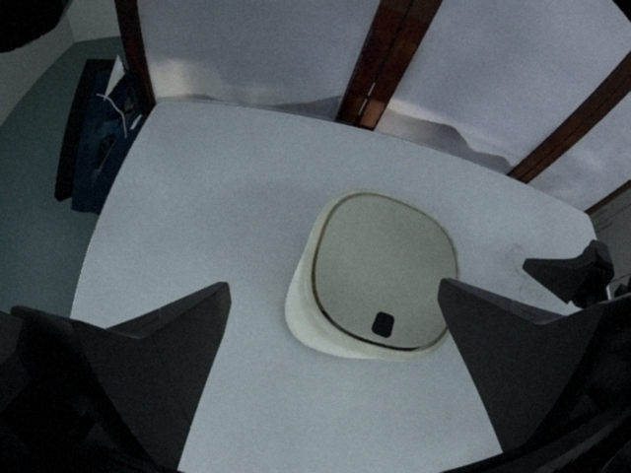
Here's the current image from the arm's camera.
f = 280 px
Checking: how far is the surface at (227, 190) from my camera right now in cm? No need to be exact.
about 35 centimetres

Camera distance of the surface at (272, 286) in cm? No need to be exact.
about 31 centimetres

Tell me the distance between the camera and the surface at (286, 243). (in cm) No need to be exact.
about 33 centimetres

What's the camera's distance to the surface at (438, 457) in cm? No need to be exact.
about 25 centimetres

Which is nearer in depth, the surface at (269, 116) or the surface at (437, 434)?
the surface at (437, 434)

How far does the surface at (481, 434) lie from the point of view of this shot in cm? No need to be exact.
about 27 centimetres

